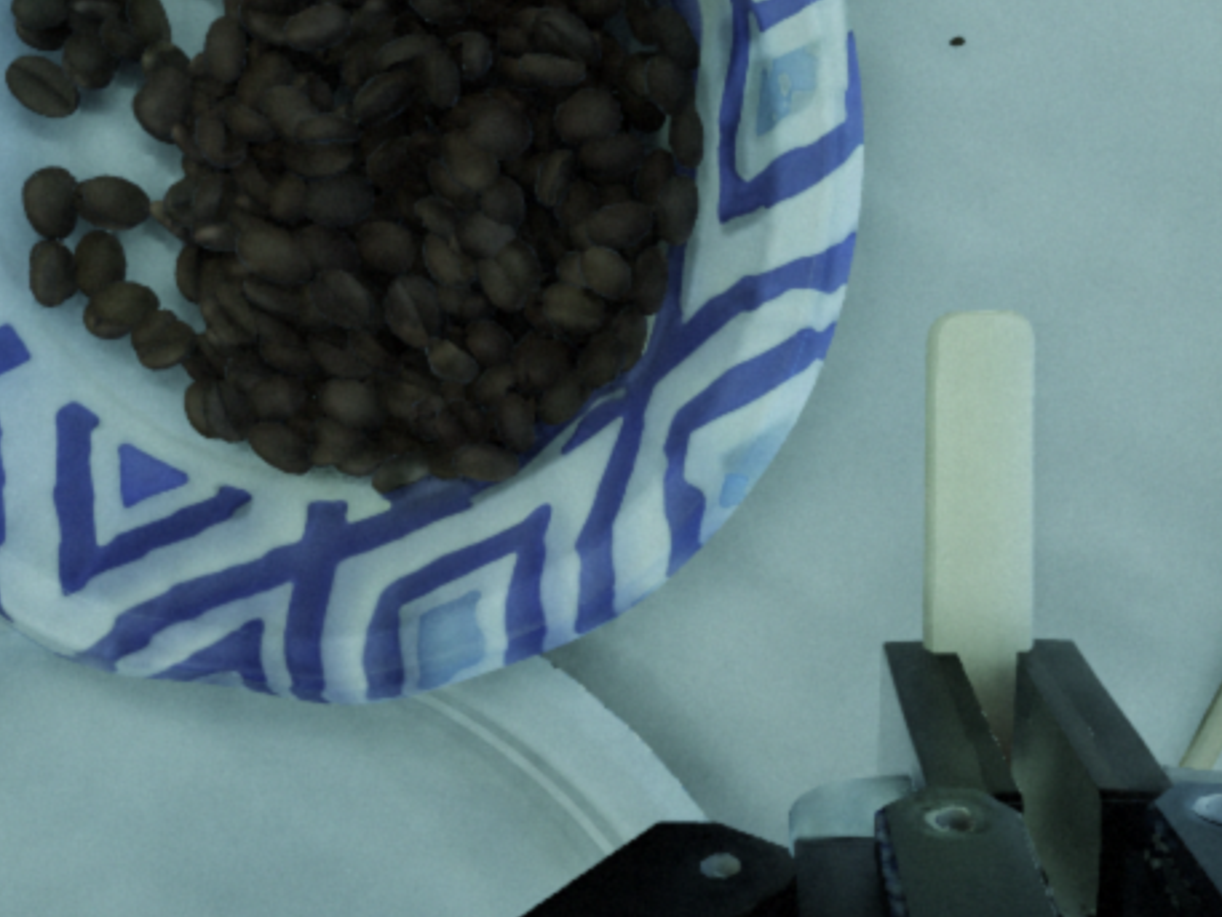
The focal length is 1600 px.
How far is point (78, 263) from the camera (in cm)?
23.9
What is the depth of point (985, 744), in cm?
14.1
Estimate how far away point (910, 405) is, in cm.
25.8
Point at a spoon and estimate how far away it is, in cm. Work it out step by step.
Pixel: (977, 447)
Opposite edges: (925, 539), (1031, 540)
Size in the image = √((1031 - 925)² + (540 - 539)²) = 106 px
Physical size ≈ 1.1 cm
Distance from the camera = focal length · physical size / size in the image = 1600 · 1.1 / 106 = 16.6 cm
